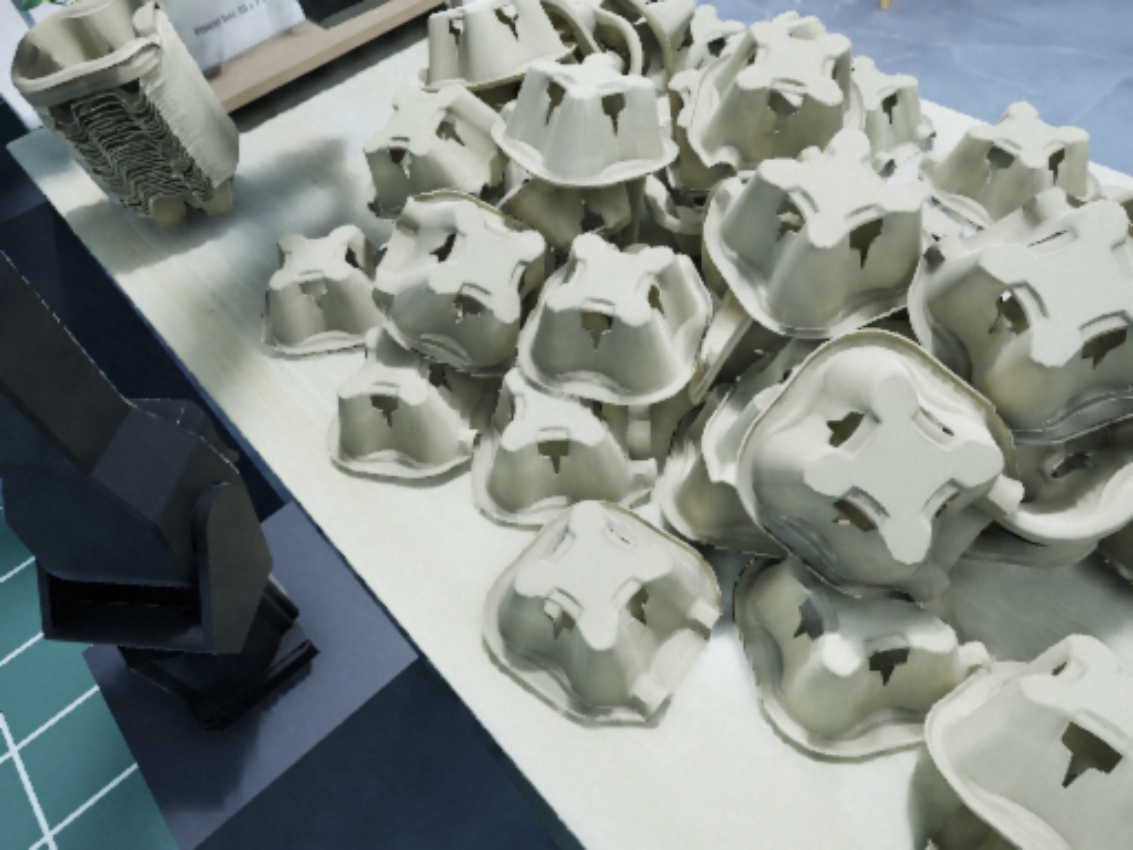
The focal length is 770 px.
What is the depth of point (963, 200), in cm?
57.0
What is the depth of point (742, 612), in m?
0.405
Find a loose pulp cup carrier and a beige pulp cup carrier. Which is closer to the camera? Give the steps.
Loose pulp cup carrier: pixel (830, 682), depth ≈ 34.2 cm
Beige pulp cup carrier: pixel (122, 80), depth ≈ 54.2 cm
Depths: 34.2 < 54.2
Closer to the camera: loose pulp cup carrier
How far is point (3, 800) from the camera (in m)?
0.709
